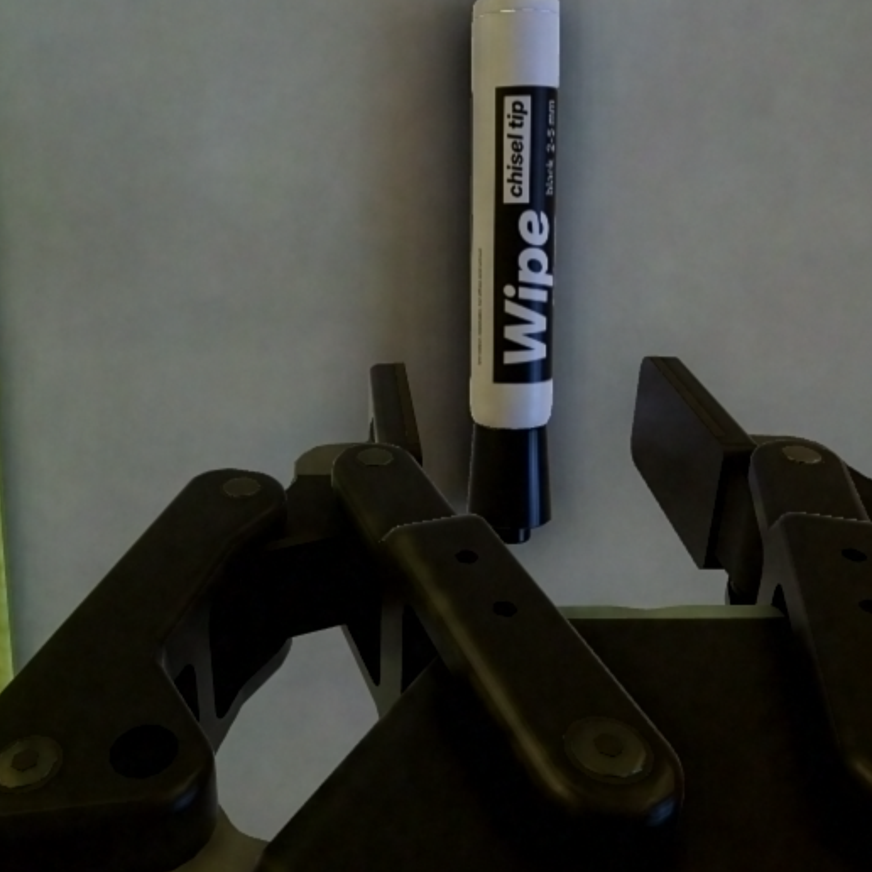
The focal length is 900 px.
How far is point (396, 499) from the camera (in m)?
0.114
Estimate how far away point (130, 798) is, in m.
0.074
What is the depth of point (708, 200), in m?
0.210
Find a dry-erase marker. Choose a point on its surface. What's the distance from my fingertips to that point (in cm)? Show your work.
Where the fingertips would meet: at (517, 401), depth: about 17.1 cm
Dry-erase marker: at (511, 179), depth: about 19.1 cm
Forward = object depth - fingertip depth = 19.1 - 17.1 = 2.0 cm
Right of the fingertips: about 0.3 cm
Down from the fingertips: about -4.6 cm
Straight-line distance = sqrt(forward^2 + right^2 + down^2) = sqrt(2.0^2 + 0.3^2 + (-4.6)^2) = 5.0 cm
